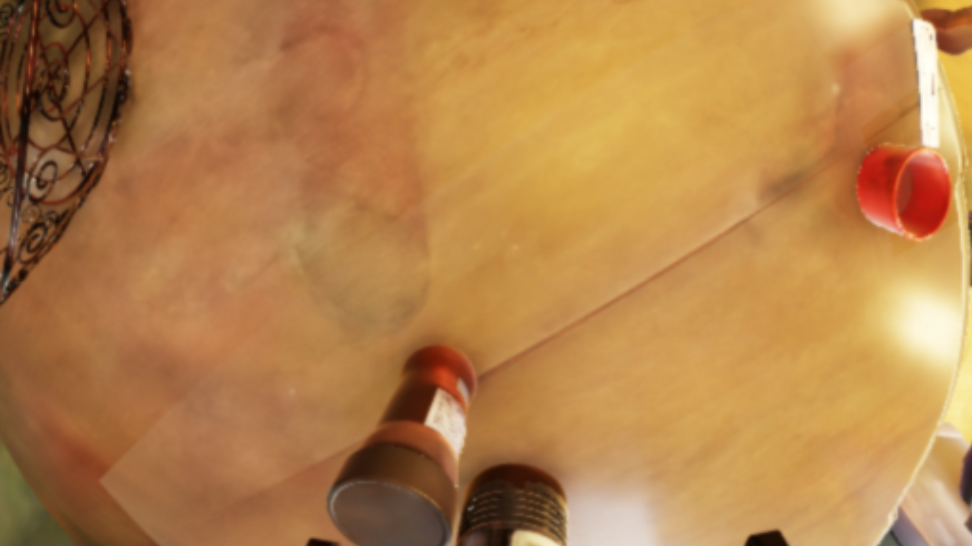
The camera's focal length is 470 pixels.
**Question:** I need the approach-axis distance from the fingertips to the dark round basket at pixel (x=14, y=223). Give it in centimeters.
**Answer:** ~4.9 cm

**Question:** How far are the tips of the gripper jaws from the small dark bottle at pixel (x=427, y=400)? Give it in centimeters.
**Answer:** ~11.8 cm

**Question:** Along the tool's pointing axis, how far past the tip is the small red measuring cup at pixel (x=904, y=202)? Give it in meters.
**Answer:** ~0.146 m

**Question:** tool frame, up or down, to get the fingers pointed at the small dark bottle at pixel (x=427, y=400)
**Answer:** Down

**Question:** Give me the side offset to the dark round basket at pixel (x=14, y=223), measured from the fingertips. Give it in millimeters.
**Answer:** 241 mm to the left

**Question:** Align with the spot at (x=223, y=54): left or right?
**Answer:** Left

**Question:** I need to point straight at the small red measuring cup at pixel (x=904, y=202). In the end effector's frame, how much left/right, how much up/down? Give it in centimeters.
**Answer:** 22.8 cm to the right; 7.0 cm up

